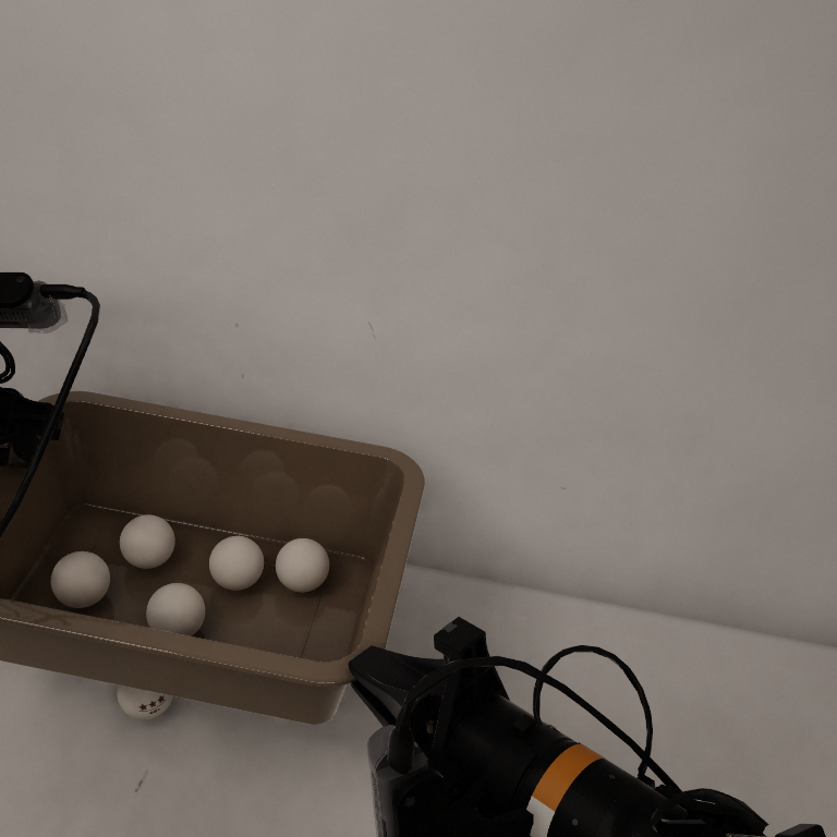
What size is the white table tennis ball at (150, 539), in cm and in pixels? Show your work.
True span ≈ 4.0 cm
Edges: (122, 554), (172, 529)
Apparent span = √((172 − 122)² + (554 − 529)²) = 56 px
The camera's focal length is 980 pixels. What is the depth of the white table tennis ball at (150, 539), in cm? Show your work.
Depth = focal length × true span ÷ apparent span = 980 × 4.0 ÷ 56 = 70.0 cm
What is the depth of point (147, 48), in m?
0.64
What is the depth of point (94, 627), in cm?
58.9
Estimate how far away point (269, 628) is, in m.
0.72
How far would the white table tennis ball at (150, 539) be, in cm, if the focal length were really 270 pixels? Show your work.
Depth = focal length × true span ÷ apparent span = 270 × 4.0 ÷ 56 = 19.3 cm
